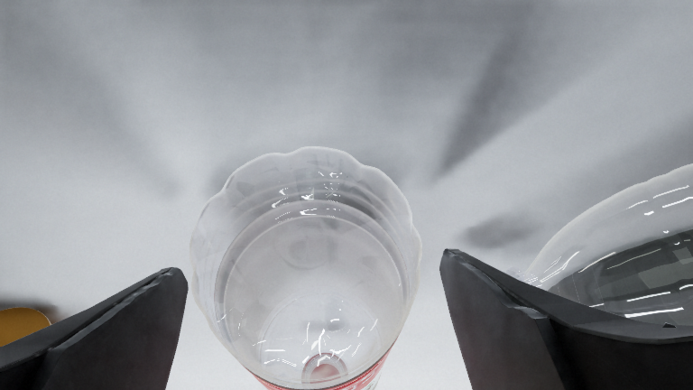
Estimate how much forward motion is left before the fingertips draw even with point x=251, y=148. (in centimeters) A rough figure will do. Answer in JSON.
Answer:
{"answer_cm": 2}
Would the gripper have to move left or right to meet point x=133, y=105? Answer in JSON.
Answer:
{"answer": "left"}
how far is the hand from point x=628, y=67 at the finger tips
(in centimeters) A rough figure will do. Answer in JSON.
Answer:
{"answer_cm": 10}
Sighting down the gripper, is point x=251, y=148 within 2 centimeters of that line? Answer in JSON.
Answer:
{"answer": false}
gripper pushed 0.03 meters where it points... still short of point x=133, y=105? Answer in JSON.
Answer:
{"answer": false}
